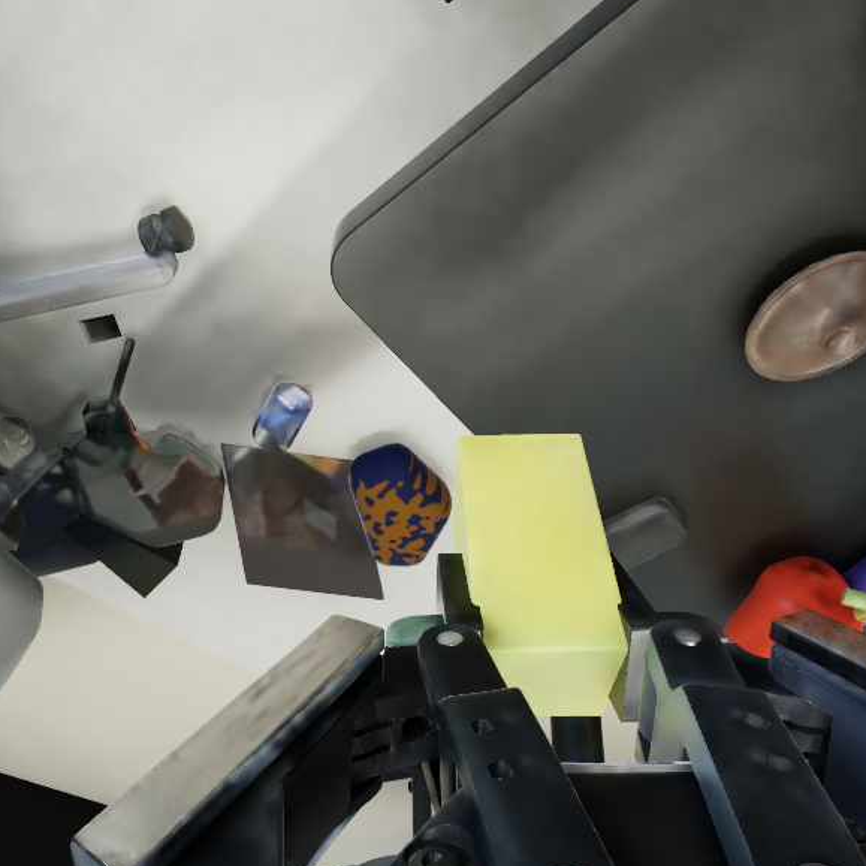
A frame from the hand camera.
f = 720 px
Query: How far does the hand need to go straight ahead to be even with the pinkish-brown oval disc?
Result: 9.2 centimeters
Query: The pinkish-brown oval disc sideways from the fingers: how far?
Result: 9.9 centimeters to the right
